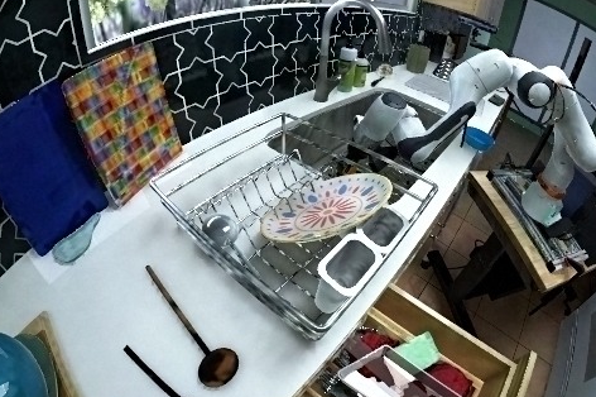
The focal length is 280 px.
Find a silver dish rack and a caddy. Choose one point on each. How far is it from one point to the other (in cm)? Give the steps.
Silver dish rack: at (258, 285), depth ≈ 30.4 cm
Caddy: at (354, 263), depth ≈ 38.3 cm
Offset across the image ≈ 11.6 cm
Depth offset = 38.3 − 30.4 = 7.9 cm
Distance = √(offset across the image² + depth offset²) = √(11.6² + 7.9²) = 14.0 cm
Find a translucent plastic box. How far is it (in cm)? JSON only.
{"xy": [392, 372], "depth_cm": 45.4}
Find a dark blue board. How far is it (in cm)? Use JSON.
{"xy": [57, 190], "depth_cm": 40.4}
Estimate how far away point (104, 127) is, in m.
0.42
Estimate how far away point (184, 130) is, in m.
0.68
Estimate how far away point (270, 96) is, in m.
0.86
